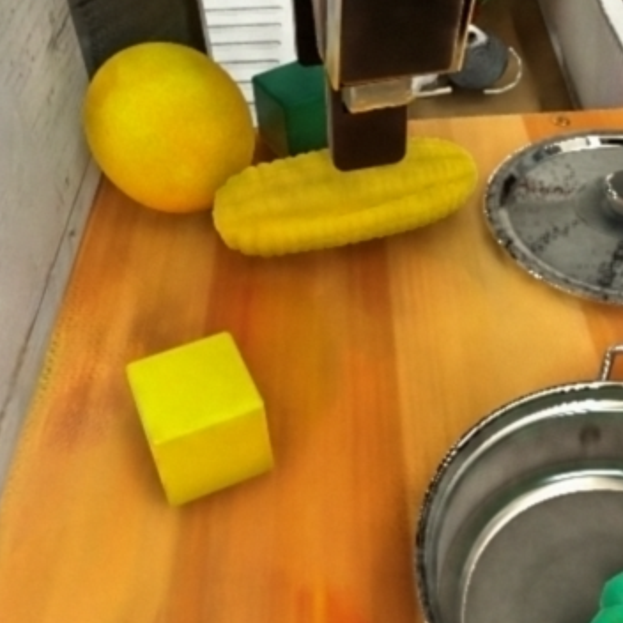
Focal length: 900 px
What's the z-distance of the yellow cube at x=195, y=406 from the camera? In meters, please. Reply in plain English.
The yellow cube at x=195, y=406 lies at roughly 0.231 m from the camera.
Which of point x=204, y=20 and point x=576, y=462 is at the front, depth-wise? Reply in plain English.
Between point x=204, y=20 and point x=576, y=462, the one closer to the camera is point x=576, y=462.
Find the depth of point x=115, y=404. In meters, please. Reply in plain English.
Point x=115, y=404 is at a depth of 0.272 m.
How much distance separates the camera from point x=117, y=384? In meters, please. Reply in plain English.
Seen from the camera, point x=117, y=384 lies at a depth of 0.277 m.
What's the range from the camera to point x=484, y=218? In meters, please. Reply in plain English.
In camera coordinates, point x=484, y=218 has a depth of 0.320 m.
